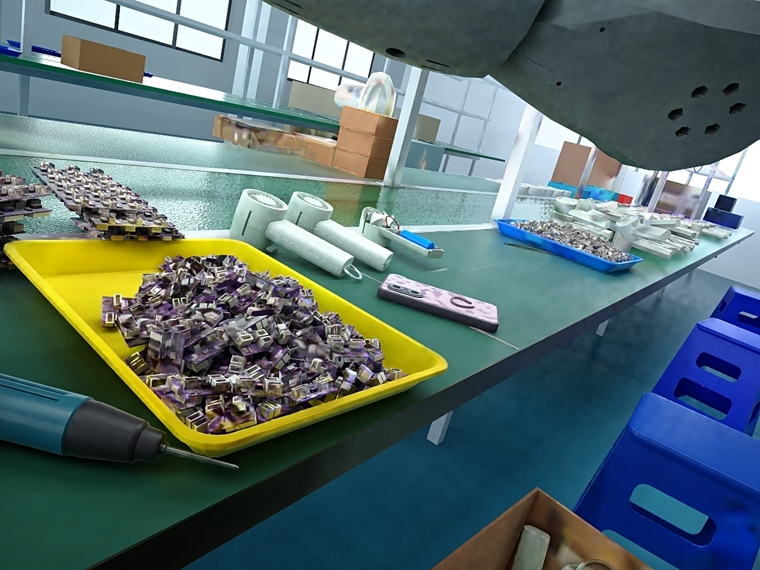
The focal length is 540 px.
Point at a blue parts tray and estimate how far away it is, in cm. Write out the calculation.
Pixel: (560, 236)
Endpoints: (509, 219), (632, 265)
Size in the image = √((632 − 509)² + (265 − 219)²) = 131 px
Physical size ≈ 34.4 cm
Distance = focal length × physical size ÷ size in the image = 540 × 34.4 ÷ 131 = 141.8 cm
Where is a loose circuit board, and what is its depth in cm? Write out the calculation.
Pixel: (195, 384)
Endpoints: (171, 388), (229, 383)
Size in the image = √((229 − 171)² + (388 − 383)²) = 58 px
Physical size ≈ 3.7 cm
Distance = focal length × physical size ÷ size in the image = 540 × 3.7 ÷ 58 = 34.4 cm
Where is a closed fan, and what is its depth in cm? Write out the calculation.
Pixel: (256, 217)
Endpoints: (235, 210), (353, 258)
Size in the image = √((353 − 235)² + (258 − 210)²) = 127 px
Physical size ≈ 16.9 cm
Distance = focal length × physical size ÷ size in the image = 540 × 16.9 ÷ 127 = 71.9 cm
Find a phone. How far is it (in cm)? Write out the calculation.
Pixel: (424, 300)
Endpoints: (380, 284), (498, 320)
Size in the image = √((498 − 380)² + (320 − 284)²) = 123 px
Physical size ≈ 15.5 cm
Distance = focal length × physical size ÷ size in the image = 540 × 15.5 ÷ 123 = 68.0 cm
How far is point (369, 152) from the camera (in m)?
1.79
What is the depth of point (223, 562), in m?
1.13
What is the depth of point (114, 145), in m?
1.23
